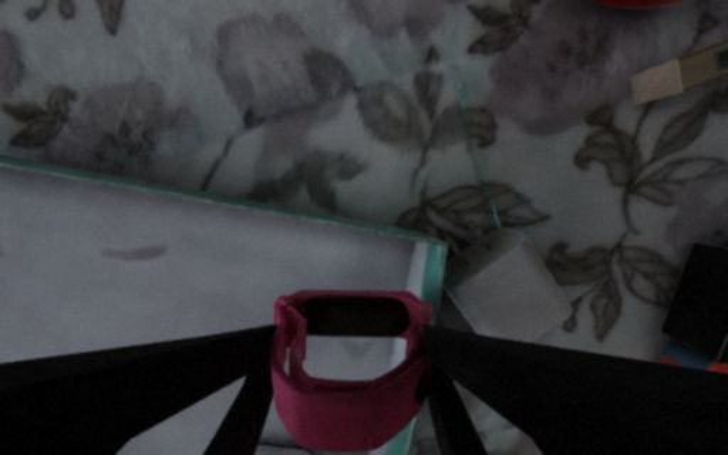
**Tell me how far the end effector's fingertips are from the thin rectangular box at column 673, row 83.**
The thin rectangular box at column 673, row 83 is located 16.9 cm from the end effector's fingertips.

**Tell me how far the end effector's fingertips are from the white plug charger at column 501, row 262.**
The white plug charger at column 501, row 262 is located 7.1 cm from the end effector's fingertips.

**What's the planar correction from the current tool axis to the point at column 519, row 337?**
The alignment correction needed for the point at column 519, row 337 in the gripper frame is 7.4 cm right and 1.4 cm down.

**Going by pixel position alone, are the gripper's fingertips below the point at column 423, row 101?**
Yes.

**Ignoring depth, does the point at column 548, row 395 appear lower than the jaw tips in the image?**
Yes.

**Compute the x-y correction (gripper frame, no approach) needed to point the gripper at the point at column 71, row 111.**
In the tool frame, pointing the fingers straight at the point at column 71, row 111 calls for a shift of 13.4 cm left and 8.9 cm up.

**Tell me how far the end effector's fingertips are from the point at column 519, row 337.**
The point at column 519, row 337 is located 8.1 cm from the end effector's fingertips.

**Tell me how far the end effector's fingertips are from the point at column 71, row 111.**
The point at column 71, row 111 is located 16.8 cm from the end effector's fingertips.

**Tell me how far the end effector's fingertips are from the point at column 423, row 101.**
The point at column 423, row 101 is located 11.2 cm from the end effector's fingertips.

